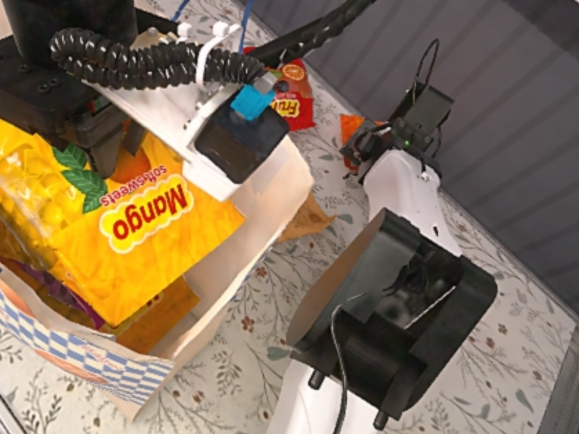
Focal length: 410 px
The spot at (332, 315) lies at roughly 0.291 m from the camera.
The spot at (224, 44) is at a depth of 0.766 m.
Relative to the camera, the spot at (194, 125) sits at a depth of 0.174 m.
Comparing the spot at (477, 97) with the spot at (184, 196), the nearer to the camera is the spot at (184, 196).
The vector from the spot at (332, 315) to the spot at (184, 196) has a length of 0.131 m.
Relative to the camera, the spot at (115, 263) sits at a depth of 0.237 m.
